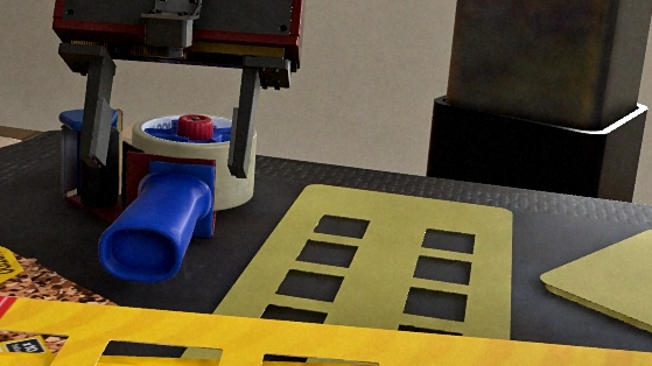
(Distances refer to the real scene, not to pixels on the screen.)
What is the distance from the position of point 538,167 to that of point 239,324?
21.42 inches

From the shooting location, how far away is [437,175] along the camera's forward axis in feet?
2.97

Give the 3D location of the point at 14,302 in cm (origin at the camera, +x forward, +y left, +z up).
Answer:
(35.9, 11.7, -4.5)

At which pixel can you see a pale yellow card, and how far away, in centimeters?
(636, 280), 62.5 centimeters

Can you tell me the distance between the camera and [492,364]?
1.118ft

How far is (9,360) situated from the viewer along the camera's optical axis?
0.32 m

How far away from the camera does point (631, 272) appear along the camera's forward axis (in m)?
0.64

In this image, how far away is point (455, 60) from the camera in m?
0.88

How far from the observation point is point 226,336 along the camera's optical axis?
1.136ft

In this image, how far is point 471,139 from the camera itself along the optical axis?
877mm

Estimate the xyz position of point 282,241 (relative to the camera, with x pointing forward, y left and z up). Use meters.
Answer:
(0.648, 0.029, -0.039)

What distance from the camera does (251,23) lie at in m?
0.57

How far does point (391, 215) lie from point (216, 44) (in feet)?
0.70
